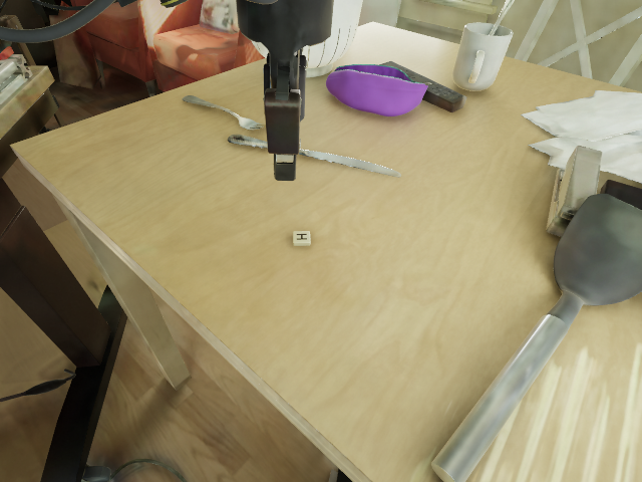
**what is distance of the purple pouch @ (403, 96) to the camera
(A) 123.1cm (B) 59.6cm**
B

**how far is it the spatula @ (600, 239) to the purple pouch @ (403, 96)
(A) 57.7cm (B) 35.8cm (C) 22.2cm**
B

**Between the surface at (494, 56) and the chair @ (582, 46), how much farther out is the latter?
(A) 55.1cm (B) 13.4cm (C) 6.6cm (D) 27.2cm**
A

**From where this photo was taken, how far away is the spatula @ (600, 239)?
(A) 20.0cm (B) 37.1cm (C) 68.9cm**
B

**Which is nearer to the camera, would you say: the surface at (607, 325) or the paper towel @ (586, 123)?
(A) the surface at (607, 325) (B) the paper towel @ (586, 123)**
A

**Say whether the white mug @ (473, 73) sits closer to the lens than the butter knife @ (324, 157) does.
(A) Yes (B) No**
B

